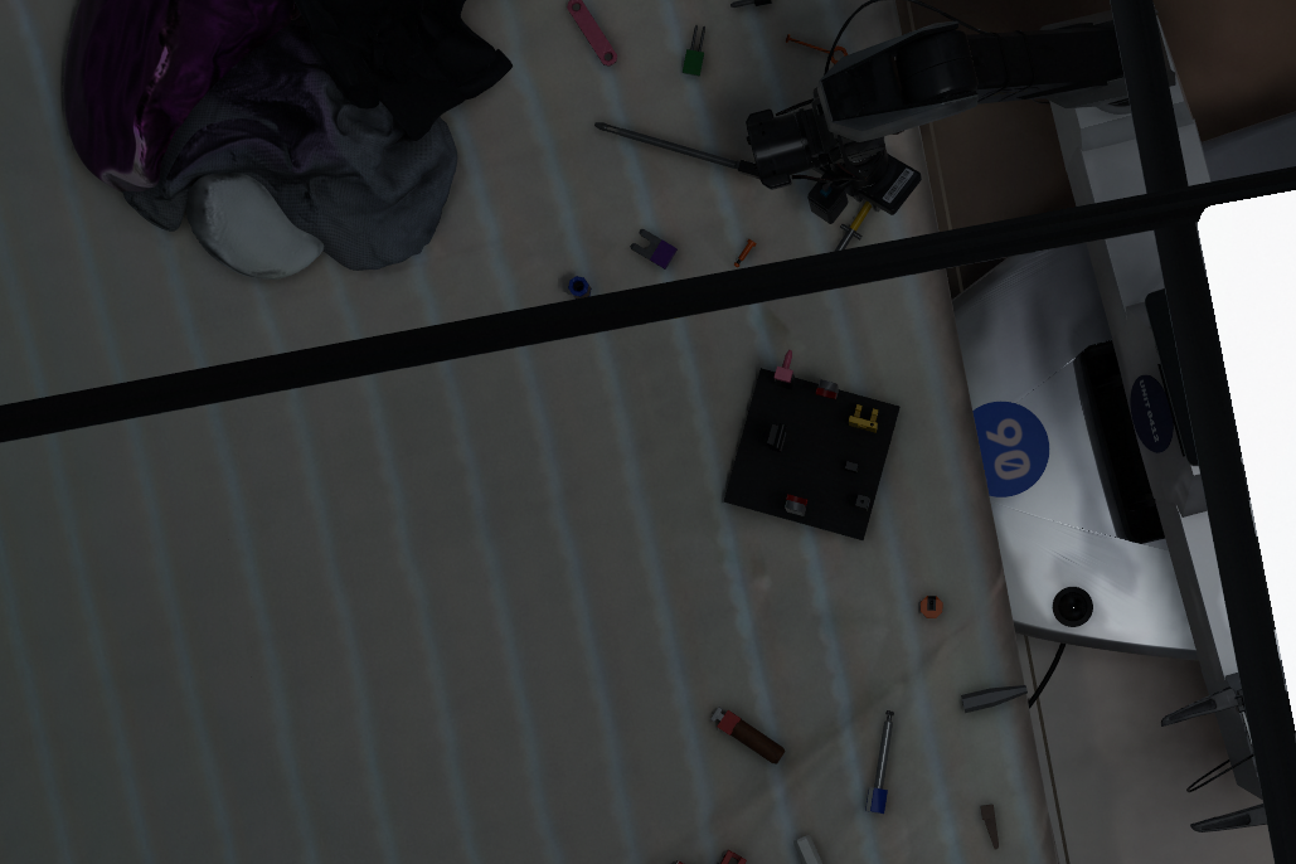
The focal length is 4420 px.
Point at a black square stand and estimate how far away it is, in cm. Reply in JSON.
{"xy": [825, 432], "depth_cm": 439.8}
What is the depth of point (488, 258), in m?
4.45
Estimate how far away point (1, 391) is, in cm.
445.3
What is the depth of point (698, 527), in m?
4.41
